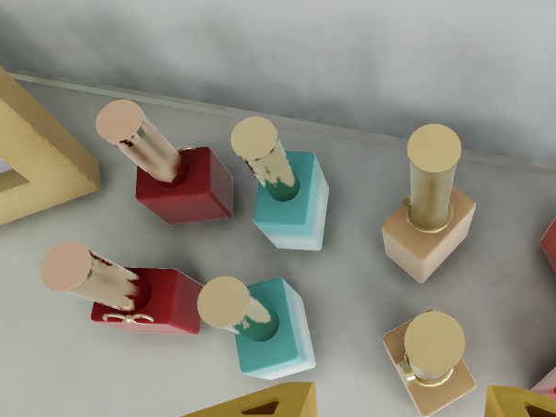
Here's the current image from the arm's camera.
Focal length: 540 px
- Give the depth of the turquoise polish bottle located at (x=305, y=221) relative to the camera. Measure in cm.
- 20.6 cm.
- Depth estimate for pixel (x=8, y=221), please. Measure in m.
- 0.279 m.
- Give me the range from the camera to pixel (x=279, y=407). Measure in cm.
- 7.7 cm.
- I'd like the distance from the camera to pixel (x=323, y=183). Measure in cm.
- 23.5 cm.
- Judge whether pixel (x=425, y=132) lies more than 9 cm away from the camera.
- Yes.
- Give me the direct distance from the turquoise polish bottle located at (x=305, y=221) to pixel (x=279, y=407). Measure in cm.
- 13.2 cm.
